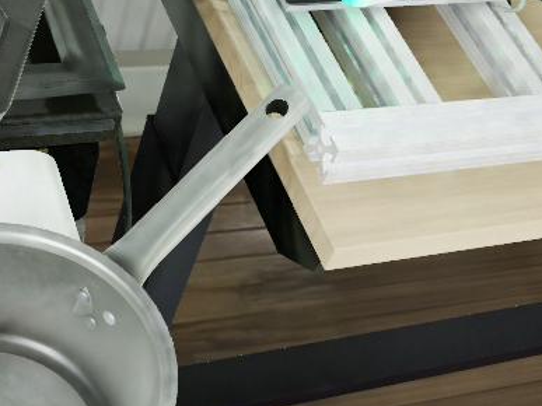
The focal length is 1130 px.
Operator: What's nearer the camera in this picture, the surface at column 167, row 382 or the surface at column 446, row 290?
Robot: The surface at column 167, row 382
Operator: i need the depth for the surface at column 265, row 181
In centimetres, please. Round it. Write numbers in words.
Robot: Eighty-nine centimetres
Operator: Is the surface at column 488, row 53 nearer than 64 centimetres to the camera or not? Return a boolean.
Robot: False
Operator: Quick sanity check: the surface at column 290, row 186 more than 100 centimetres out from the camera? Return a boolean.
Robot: False
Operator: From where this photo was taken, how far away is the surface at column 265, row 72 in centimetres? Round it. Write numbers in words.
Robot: Eighty-nine centimetres
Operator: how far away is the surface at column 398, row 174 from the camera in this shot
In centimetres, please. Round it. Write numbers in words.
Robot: Eighty-five centimetres
